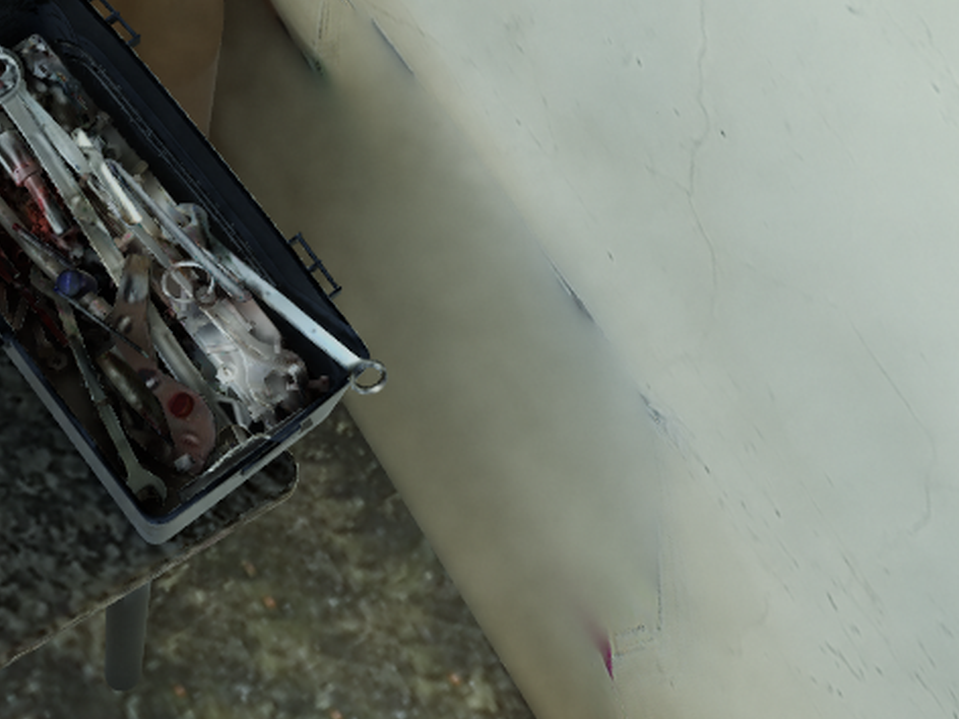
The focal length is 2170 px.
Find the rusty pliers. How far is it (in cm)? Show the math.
Location: (185, 427)
Edge pixels: (117, 294), (191, 473)
Span in the image = sqrt((191 - 117)^2 + (473 - 294)^2) = 194 px
True span: about 10.8 cm
Distance = focal length * true span / span in the image = 2170 * 10.8 / 194 = 120.8 cm
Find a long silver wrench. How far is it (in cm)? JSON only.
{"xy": [104, 252], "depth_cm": 122.0}
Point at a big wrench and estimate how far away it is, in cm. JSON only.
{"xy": [230, 328], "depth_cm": 121.1}
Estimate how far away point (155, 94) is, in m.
1.208
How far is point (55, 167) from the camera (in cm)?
123.3
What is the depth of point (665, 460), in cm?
136.0
